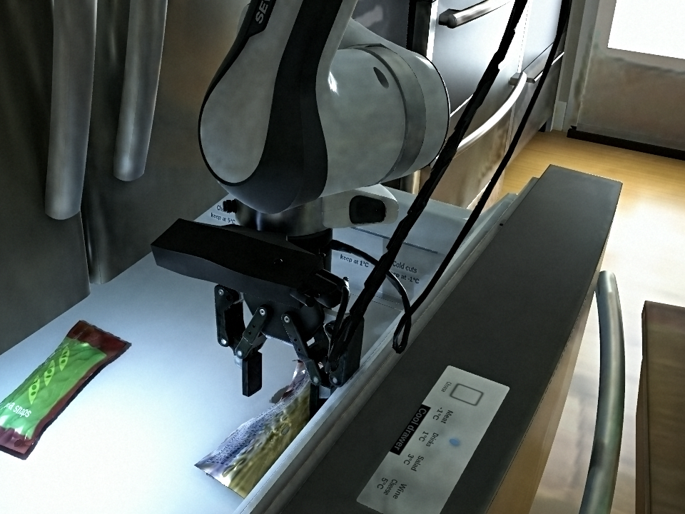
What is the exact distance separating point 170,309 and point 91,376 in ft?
0.43

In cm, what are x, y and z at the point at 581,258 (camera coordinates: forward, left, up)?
(74.0, -20.8, -0.1)

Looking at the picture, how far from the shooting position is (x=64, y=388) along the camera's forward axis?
2.496 ft

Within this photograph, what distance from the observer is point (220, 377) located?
0.81m

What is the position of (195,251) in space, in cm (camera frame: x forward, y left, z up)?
(62.1, 11.0, 0.4)

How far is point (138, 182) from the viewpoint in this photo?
0.65 meters

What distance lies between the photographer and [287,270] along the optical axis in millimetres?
588

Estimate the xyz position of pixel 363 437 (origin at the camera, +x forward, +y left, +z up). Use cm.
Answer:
(53.5, -1.3, -11.5)

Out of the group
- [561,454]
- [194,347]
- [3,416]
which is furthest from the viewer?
[561,454]

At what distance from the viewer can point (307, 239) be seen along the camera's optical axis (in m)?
0.66

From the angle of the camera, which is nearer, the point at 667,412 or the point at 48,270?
the point at 48,270

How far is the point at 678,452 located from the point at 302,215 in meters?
0.37

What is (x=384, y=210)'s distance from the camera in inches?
26.44

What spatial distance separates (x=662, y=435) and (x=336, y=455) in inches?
13.45

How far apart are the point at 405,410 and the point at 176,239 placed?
22.1 centimetres

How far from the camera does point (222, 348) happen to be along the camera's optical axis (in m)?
0.85

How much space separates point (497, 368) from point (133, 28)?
0.34 m

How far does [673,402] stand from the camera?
75.8 cm

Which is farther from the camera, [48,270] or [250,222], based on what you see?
[250,222]

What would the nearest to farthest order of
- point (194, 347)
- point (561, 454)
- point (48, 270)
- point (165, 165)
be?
point (48, 270), point (165, 165), point (194, 347), point (561, 454)

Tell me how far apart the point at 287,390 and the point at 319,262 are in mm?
227

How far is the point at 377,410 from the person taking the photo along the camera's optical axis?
0.56 metres

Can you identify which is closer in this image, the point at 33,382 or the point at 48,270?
the point at 48,270
